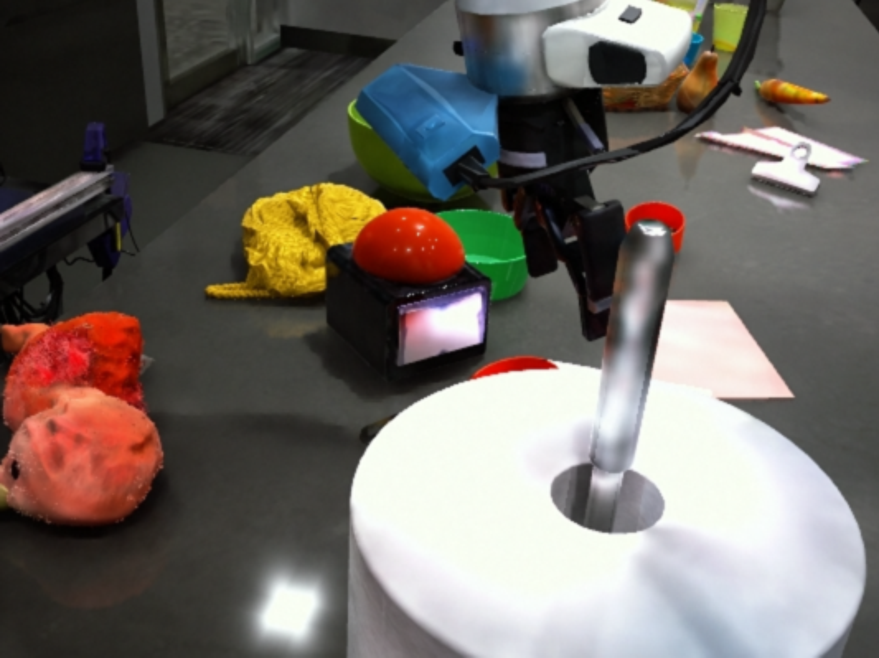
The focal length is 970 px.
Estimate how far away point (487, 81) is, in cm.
54.4
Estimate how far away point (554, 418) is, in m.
0.363
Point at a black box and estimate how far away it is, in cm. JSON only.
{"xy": [404, 319], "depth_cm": 73.5}
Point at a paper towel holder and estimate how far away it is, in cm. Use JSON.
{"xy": [614, 442], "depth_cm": 30.3}
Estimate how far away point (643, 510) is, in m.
0.341
